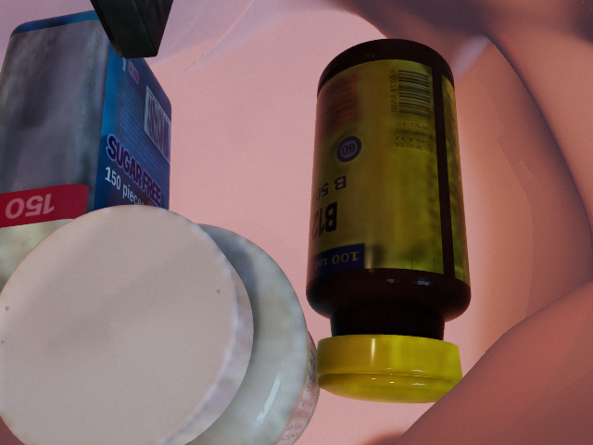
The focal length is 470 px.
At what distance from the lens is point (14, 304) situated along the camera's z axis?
2.84 inches

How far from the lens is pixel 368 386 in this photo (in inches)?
4.54

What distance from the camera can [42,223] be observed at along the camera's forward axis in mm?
120

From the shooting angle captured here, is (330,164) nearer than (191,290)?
No

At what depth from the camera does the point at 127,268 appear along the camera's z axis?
0.073 m

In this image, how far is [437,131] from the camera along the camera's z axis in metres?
0.140

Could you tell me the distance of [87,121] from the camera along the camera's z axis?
0.133 metres

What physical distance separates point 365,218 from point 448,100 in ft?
0.172

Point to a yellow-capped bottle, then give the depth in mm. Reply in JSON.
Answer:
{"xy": [382, 174], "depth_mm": 130}

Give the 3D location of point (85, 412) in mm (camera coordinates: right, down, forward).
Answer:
(-29, 26, 65)

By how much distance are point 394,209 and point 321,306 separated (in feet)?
0.114

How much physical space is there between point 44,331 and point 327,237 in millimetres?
78

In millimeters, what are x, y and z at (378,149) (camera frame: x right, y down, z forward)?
(23, -21, 133)

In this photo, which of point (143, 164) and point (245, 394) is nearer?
point (245, 394)

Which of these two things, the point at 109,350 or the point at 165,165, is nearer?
the point at 109,350

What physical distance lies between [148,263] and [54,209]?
0.207 ft

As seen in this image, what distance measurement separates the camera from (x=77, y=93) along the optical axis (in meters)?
0.136

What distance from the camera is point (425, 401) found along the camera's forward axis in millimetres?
124
